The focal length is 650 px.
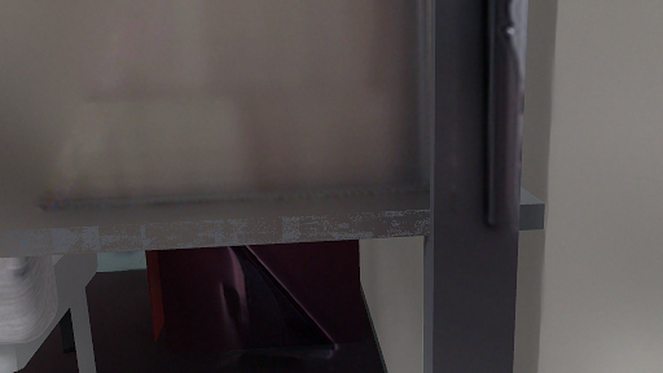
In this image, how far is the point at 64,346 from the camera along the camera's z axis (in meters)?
1.80

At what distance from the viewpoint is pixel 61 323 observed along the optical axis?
70.41 inches
